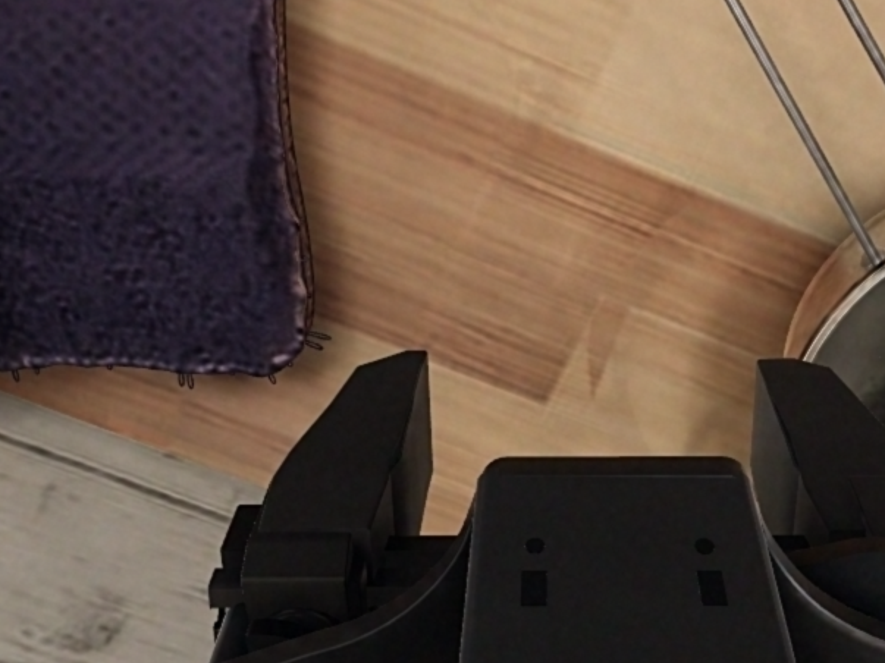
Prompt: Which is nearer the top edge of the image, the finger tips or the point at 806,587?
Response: The finger tips

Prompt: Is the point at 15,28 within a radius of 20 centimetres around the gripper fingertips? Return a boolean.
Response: True

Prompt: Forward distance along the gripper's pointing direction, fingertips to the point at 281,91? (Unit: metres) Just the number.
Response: 0.047

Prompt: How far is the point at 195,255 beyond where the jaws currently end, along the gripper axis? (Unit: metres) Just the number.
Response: 0.042

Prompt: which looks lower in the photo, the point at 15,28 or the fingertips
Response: The fingertips

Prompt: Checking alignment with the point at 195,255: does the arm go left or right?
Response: left

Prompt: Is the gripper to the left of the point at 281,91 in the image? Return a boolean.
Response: False

